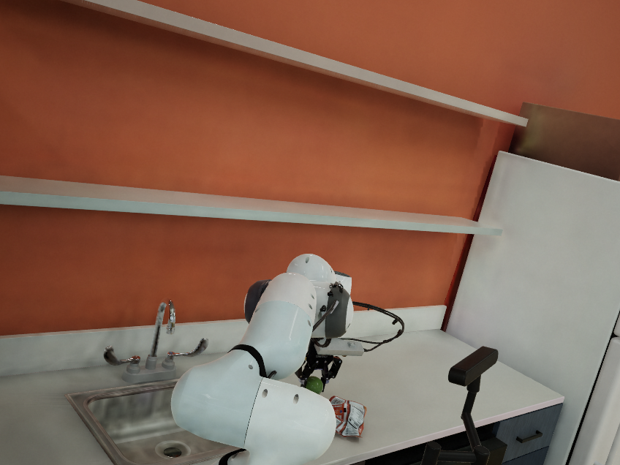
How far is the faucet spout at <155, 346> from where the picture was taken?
~5.7 feet
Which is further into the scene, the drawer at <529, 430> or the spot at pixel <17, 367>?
the drawer at <529, 430>
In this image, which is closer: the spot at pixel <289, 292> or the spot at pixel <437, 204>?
the spot at pixel <289, 292>
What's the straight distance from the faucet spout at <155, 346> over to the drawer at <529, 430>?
~4.3 feet
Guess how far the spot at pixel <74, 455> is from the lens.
~4.5 feet
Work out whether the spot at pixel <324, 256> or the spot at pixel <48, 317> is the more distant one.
the spot at pixel <324, 256>
